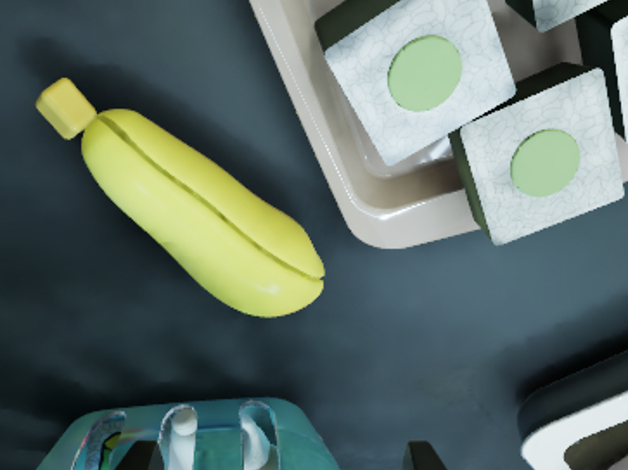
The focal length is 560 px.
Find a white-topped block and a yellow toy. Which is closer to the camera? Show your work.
White-topped block: pixel (412, 35), depth ≈ 13.1 cm
Yellow toy: pixel (196, 228), depth ≈ 15.6 cm
Compare the depths: 13.1 < 15.6
Closer: white-topped block
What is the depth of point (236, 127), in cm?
16.8
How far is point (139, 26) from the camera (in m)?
0.15
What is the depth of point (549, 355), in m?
0.26
